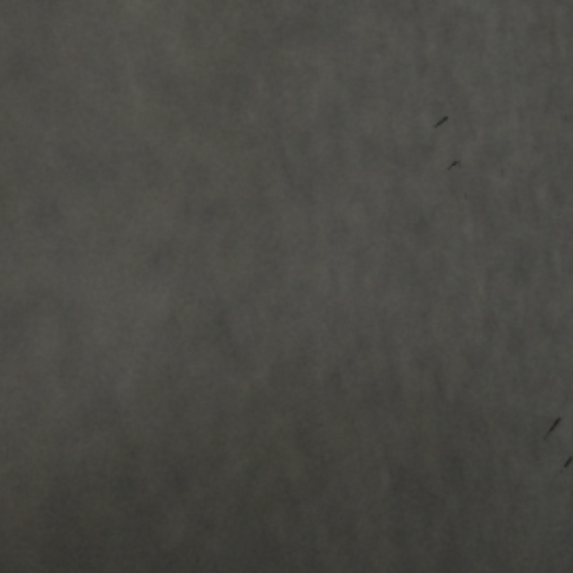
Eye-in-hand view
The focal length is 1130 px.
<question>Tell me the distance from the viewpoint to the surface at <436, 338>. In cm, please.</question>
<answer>Approximately 9.9 cm.</answer>
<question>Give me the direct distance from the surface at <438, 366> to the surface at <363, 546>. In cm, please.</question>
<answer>Approximately 1.8 cm.</answer>
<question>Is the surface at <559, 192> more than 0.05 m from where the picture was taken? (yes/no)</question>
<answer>Yes.</answer>
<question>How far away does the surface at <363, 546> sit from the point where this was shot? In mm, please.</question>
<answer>Approximately 88 mm.</answer>
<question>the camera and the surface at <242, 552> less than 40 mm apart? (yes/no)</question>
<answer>No.</answer>
